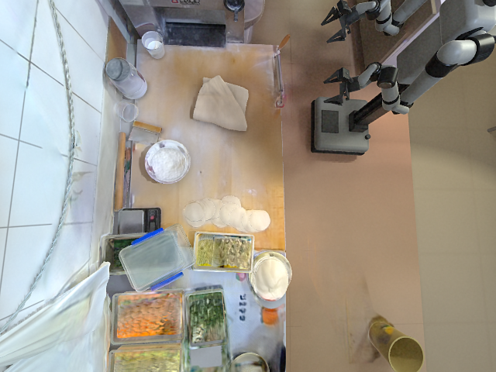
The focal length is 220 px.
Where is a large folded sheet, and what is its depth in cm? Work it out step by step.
Location: (210, 99)
Edge pixels: (198, 94), (245, 108)
Span in the image = √((245 - 198)² + (108 - 94)²) = 49 px
Actual span ≈ 26.2 cm
Depth = focal length × actual span / span in the image = 220 × 26.2 / 49 = 117.6 cm
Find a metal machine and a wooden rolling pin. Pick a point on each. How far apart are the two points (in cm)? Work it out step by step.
Metal machine: pixel (198, 31), depth ≈ 127.3 cm
Wooden rolling pin: pixel (121, 183), depth ≈ 116.1 cm
Difference across the image ≈ 94.8 cm
Depth difference = 127.3 - 116.1 = 11.2 cm
Distance = √(difference across the image² + depth difference²) = √(94.8² + 11.2²) = 95.5 cm
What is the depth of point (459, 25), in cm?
83.5
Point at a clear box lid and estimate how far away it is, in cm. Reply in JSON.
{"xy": [184, 250], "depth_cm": 105.0}
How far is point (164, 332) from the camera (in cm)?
102.3
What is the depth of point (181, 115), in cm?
122.1
